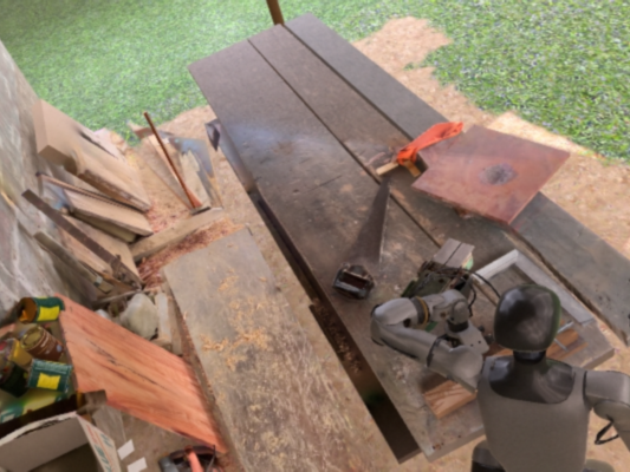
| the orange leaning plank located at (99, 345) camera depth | 2.3 m |
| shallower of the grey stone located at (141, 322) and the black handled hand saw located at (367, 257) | The black handled hand saw |
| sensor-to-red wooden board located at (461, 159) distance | 2.1 m |
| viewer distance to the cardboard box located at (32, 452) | 1.8 m |
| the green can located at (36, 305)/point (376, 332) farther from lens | The green can located at (36, 305) |
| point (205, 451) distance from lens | 2.5 m |
